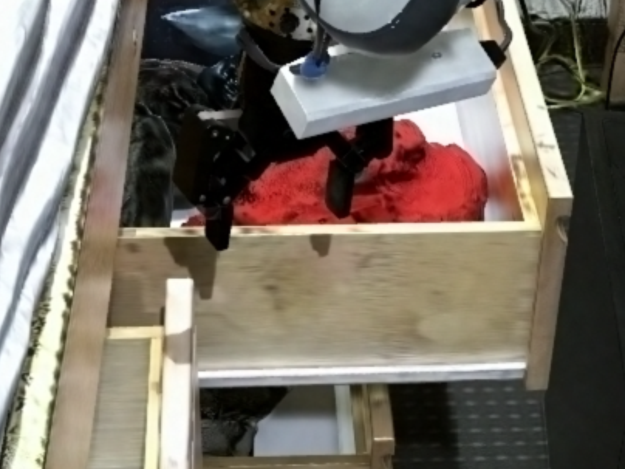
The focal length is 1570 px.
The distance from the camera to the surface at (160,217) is 136 cm.
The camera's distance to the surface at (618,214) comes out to 165 cm.
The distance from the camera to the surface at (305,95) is 87 cm.
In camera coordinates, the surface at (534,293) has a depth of 126 cm.
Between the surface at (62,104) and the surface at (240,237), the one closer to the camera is the surface at (62,104).
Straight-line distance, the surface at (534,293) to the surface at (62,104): 56 cm.
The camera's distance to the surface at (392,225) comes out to 123 cm.
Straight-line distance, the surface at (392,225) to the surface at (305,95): 37 cm.
